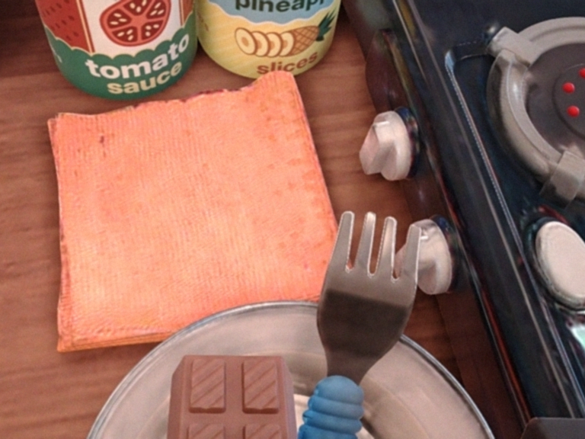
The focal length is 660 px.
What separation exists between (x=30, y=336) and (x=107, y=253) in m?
0.041

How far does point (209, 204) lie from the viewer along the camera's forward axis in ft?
0.835

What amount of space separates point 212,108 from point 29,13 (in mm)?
105

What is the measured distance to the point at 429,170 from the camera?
241 millimetres

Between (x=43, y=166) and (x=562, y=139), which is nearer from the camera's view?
(x=562, y=139)

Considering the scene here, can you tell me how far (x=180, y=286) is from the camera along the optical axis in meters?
0.240

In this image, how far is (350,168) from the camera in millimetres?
281

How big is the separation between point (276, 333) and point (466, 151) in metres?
0.092

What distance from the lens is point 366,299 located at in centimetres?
19.6

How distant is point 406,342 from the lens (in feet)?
0.651

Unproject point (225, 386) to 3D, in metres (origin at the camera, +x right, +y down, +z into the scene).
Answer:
(-0.018, 0.044, 0.174)

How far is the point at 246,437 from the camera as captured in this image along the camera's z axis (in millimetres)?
162

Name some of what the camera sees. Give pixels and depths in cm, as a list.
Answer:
- blue handled utensil [371, 319]: 19.6 cm

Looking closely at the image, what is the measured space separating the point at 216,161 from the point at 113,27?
0.064 metres

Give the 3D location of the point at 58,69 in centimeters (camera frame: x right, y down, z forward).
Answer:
(-10.4, -6.7, 29.1)

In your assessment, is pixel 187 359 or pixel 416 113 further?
pixel 416 113

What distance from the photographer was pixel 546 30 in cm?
26.0

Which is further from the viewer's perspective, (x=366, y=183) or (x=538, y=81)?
(x=366, y=183)
